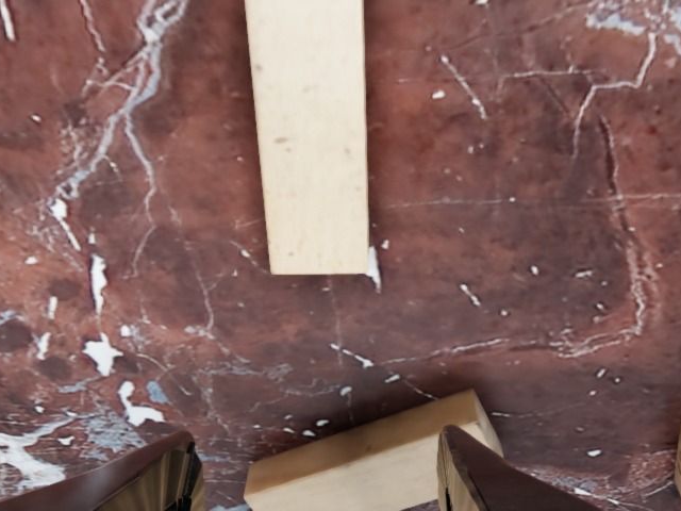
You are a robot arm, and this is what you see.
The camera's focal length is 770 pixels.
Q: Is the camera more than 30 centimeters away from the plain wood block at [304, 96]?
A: Nope
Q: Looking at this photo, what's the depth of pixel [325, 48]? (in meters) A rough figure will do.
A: About 0.16 meters
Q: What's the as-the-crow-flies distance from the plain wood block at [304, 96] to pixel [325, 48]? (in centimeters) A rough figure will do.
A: About 1 centimeter
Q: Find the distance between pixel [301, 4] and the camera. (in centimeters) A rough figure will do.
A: About 16 centimeters
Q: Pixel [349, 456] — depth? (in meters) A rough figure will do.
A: About 0.23 meters
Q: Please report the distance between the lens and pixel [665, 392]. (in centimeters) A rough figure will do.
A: About 22 centimeters
